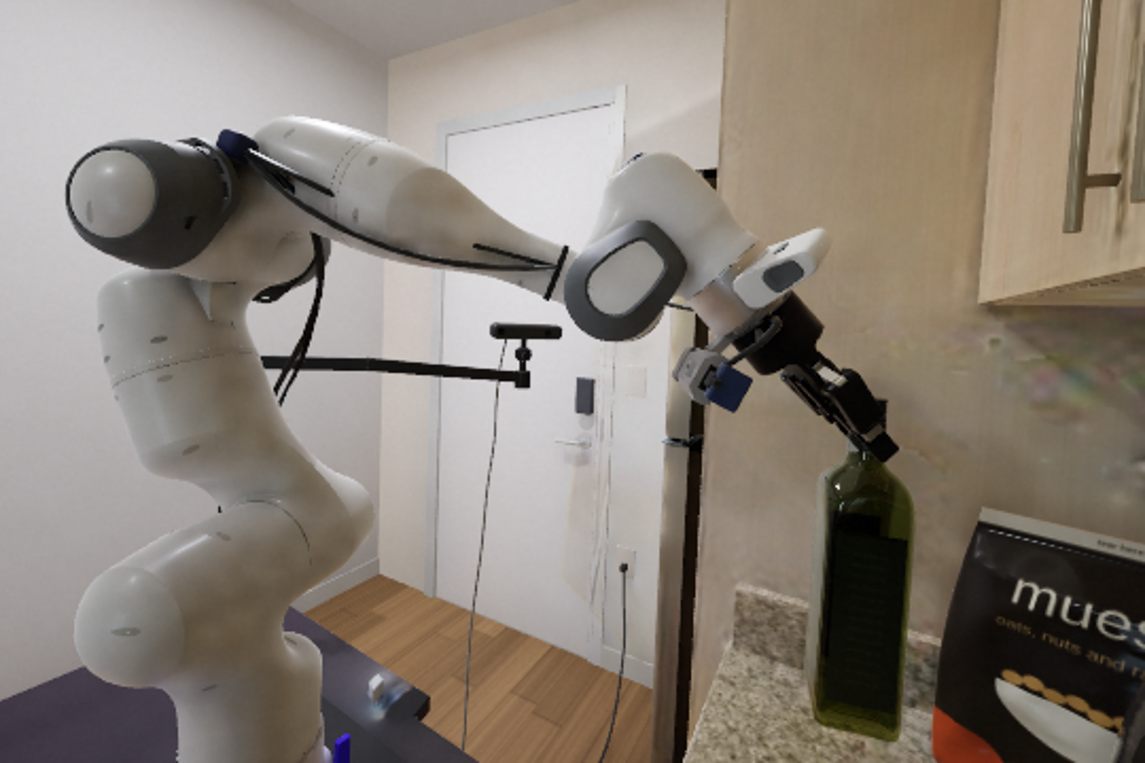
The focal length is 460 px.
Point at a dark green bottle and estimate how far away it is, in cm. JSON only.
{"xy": [859, 624], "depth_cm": 41.5}
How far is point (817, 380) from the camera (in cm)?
40.3
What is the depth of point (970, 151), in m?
0.641
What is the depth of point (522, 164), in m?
2.083
